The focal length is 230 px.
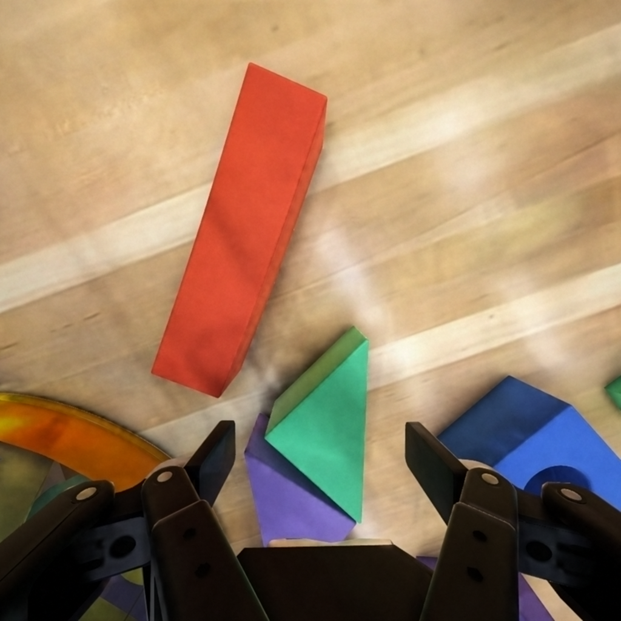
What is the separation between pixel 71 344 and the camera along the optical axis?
15.1cm

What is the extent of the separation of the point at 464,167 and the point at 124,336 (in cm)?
23.8

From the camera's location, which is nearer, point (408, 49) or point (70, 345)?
point (408, 49)

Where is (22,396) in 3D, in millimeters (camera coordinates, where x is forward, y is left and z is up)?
(150, 188, -56)

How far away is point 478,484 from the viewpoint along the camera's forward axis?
0.225 ft

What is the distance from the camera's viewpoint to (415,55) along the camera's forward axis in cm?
13.1

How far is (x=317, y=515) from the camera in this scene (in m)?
0.12

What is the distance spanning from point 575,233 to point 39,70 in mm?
332

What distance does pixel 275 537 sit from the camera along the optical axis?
127 mm

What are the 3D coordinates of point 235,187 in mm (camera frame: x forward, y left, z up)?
(104, 34, 56)

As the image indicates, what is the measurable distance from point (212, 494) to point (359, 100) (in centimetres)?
20.9

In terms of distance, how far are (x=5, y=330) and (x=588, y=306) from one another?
0.38 meters

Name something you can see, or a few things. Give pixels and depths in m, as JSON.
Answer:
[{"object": "green triangle block", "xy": [319, 432], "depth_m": 0.119}, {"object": "long red block", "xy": [227, 253], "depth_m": 0.108}]

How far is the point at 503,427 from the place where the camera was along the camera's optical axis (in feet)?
0.44

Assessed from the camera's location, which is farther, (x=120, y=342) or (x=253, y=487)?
(x=120, y=342)

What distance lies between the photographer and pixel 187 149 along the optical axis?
0.14 meters

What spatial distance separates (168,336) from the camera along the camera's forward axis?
113mm
